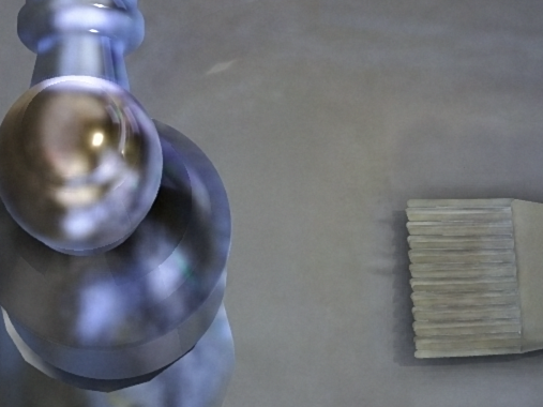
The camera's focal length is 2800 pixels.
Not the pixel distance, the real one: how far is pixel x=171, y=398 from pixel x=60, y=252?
34 millimeters.
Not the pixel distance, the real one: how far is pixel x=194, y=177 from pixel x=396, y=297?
378 millimeters.
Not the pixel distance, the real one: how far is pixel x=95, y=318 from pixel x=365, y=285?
383 millimeters.
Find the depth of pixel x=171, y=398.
349 millimeters.
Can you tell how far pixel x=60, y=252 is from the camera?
322 millimeters.
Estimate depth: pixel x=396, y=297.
705 millimeters.
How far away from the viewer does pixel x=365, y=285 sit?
706 millimeters.
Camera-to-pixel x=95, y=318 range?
326 millimeters.
